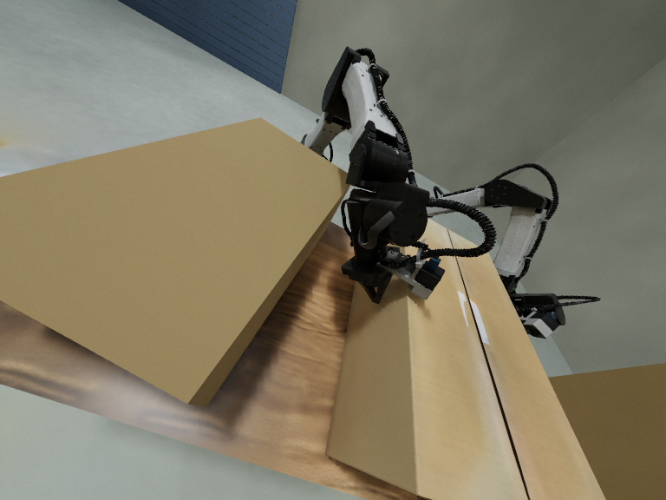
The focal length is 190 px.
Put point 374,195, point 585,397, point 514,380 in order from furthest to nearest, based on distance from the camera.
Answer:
point 585,397 → point 514,380 → point 374,195

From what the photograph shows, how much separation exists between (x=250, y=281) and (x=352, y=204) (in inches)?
6.90

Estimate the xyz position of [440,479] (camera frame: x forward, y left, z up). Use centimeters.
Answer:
(18.2, -10.1, -21.6)

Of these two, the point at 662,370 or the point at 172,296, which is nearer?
the point at 172,296

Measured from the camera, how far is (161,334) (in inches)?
6.55

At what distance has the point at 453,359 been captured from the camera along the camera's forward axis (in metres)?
0.271

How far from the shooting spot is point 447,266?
41.0cm

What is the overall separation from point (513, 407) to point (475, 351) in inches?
2.86

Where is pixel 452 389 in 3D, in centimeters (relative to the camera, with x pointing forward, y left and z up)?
(24.3, -14.9, -17.4)

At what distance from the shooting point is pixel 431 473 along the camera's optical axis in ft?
0.597

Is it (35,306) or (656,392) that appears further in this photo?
(656,392)

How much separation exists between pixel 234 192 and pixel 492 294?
541 mm

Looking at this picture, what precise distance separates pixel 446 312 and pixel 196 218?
1.301 ft

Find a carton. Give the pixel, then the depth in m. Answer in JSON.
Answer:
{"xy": [135, 225], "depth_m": 0.211}

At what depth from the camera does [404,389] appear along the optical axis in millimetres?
234

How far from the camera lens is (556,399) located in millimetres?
306

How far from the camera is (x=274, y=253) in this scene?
10.28 inches

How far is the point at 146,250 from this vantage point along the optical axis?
200 millimetres
